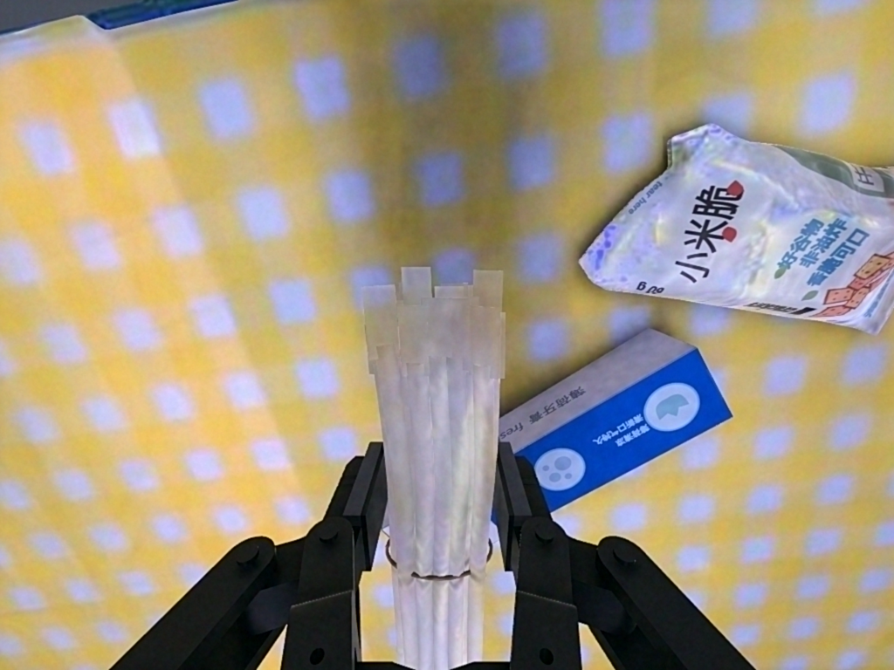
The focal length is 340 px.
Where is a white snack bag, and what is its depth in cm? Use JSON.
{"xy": [749, 197], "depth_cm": 16.7}
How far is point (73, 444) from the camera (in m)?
0.252
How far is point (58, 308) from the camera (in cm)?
21.9
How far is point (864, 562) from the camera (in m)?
0.288
